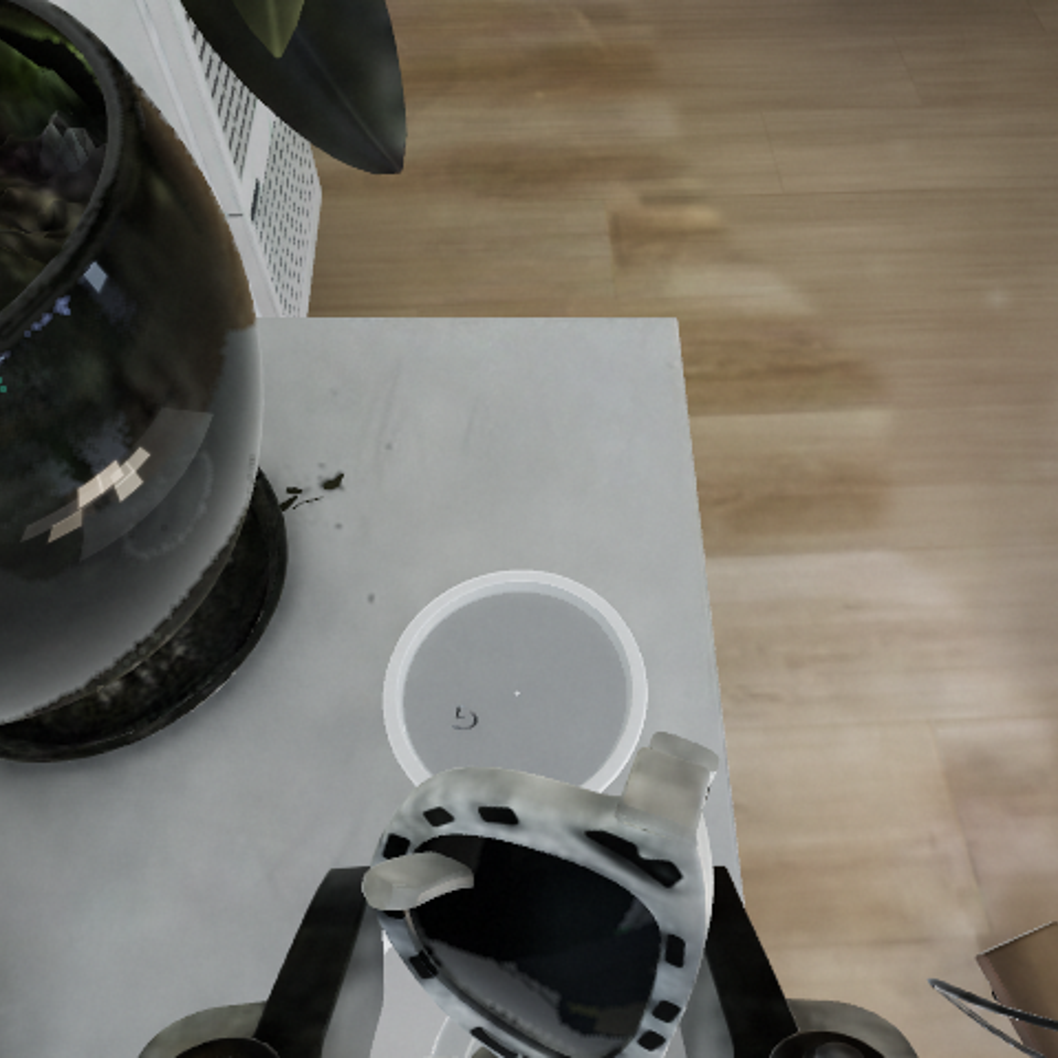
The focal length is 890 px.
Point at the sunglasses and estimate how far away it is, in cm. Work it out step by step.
Pixel: (457, 887)
Edge pixels: (363, 894), (711, 894)
Span in the image = 711 - 363 = 348 px
Actual span ≈ 3.8 cm
Depth = focal length · actual span / span in the image = 890 · 3.8 / 348 = 9.7 cm
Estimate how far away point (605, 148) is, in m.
1.561
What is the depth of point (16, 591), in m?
0.233
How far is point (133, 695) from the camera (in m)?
0.395
